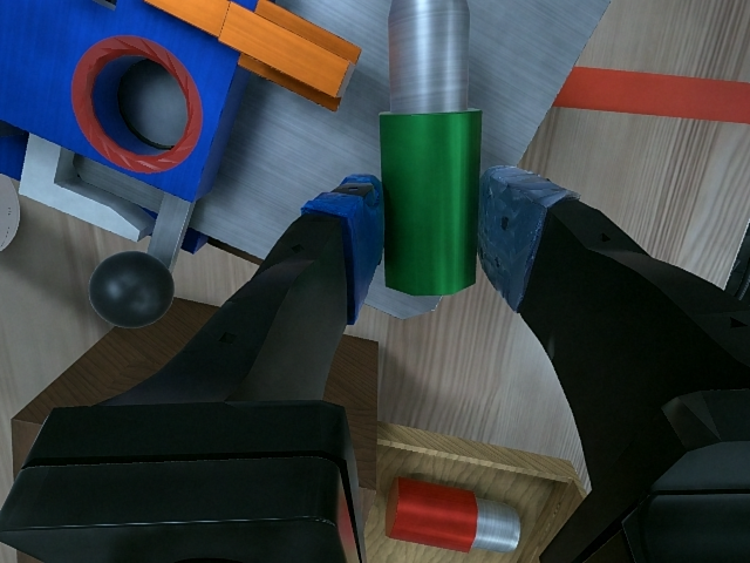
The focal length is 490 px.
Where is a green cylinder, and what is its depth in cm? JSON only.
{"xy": [427, 110], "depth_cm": 10.1}
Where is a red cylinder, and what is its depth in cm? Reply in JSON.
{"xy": [462, 514], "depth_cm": 23.6}
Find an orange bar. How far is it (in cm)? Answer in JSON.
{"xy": [271, 51], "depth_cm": 9.9}
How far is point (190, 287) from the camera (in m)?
0.30
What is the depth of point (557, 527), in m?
0.25
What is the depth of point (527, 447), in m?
0.34
